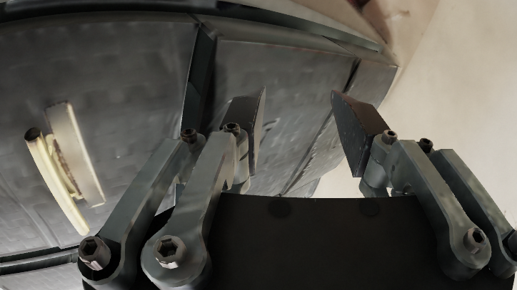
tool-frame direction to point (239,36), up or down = up
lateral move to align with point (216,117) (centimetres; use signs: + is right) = -6.0
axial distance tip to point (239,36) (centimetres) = 3.3
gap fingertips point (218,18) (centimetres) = 10.7
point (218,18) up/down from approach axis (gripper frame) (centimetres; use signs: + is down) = -4.0
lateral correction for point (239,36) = left
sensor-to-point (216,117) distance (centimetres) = 17.4
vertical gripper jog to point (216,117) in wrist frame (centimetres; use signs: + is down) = 3.2
